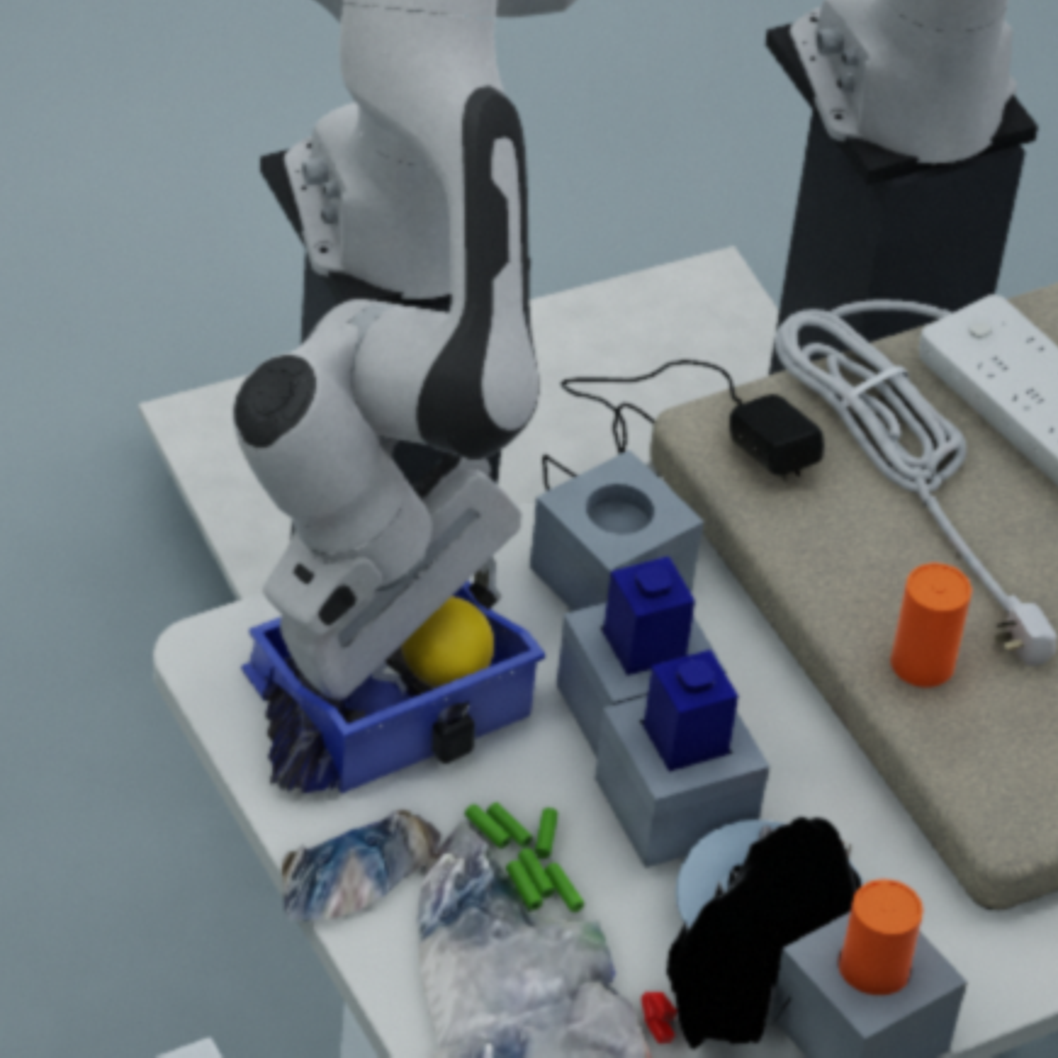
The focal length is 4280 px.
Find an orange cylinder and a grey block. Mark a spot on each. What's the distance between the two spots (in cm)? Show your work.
Orange cylinder: pixel (915, 633), depth ~ 317.4 cm
Grey block: pixel (733, 779), depth ~ 310.5 cm
Offset across the image ~ 17.6 cm
Depth offset = 317.4 - 310.5 = 6.9 cm
Straight-line distance = sqrt(offset across the image**2 + depth offset**2) = sqrt(17.6**2 + 6.9**2) = 18.9 cm
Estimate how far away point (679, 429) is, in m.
3.390
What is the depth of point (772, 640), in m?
3.302
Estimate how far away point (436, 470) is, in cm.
314.1
